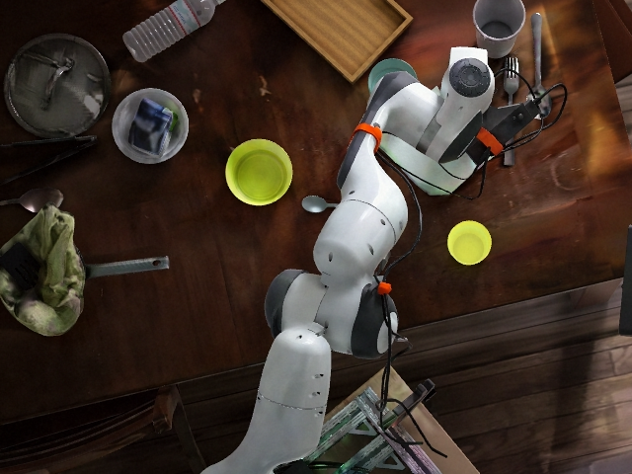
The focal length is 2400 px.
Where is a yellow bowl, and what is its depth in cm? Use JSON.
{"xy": [252, 167], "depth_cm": 429.9}
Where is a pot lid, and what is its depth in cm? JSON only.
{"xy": [63, 85], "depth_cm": 431.7}
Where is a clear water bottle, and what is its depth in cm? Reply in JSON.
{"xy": [179, 16], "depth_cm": 428.1}
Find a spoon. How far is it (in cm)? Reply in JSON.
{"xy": [536, 34], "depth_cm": 432.4}
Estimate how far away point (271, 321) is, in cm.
379.1
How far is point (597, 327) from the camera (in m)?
5.004
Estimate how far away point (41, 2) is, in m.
4.351
